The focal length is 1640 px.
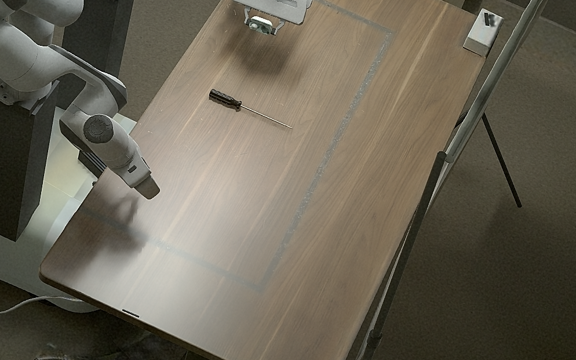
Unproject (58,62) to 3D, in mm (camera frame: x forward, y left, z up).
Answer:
(3681, 516, 263)

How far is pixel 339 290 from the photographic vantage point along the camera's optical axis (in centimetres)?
398.2

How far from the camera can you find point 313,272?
4000 millimetres

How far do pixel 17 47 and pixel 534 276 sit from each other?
2.302m

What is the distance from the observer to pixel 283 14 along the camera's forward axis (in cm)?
429.5

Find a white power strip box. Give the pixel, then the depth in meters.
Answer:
(483, 25), 4.656 meters

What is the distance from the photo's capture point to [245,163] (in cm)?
418.4

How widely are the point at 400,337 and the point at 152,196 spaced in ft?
4.549

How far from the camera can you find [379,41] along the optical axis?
4590 mm

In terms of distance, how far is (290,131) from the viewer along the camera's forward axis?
14.072 ft

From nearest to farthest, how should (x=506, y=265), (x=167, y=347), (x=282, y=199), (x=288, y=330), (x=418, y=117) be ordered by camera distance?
(x=288, y=330)
(x=282, y=199)
(x=418, y=117)
(x=167, y=347)
(x=506, y=265)

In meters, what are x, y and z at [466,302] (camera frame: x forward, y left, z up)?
(5.184, -0.563, -0.387)

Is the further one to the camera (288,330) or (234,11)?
(234,11)

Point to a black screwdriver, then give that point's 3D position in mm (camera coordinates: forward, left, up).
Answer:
(219, 95), at (4290, 178, 221)

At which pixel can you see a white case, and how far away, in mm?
(264, 29), 4312 mm

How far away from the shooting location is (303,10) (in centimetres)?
429.3

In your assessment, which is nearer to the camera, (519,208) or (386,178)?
(386,178)

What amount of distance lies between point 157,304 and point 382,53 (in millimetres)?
1121

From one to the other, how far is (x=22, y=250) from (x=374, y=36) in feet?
3.809

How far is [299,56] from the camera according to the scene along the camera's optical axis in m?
4.480
